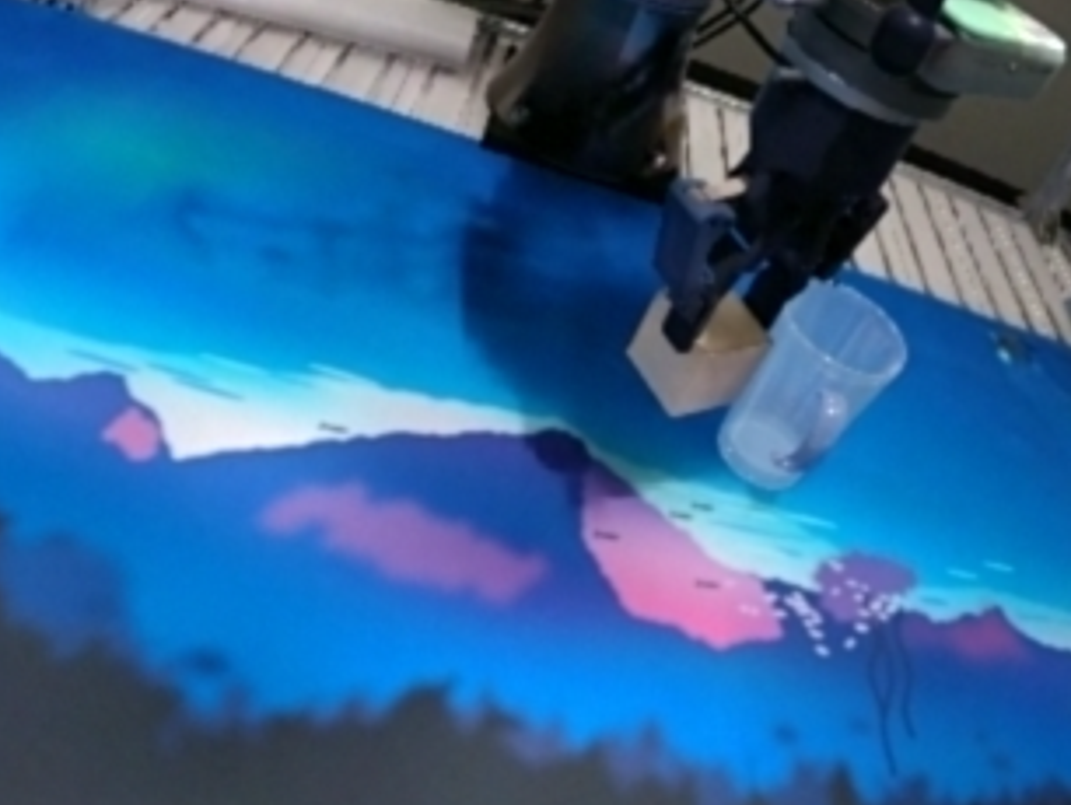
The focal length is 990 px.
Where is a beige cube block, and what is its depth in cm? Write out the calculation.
Location: (733, 344)
Edge pixels: (648, 382), (748, 310)
Size in the image = √((748 − 648)² + (382 − 310)²) = 123 px
Physical size ≈ 6.9 cm
Distance = focal length × physical size / size in the image = 990 × 6.9 / 123 = 55.5 cm
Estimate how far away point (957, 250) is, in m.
1.063
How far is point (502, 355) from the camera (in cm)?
68.9
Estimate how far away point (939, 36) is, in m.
0.336
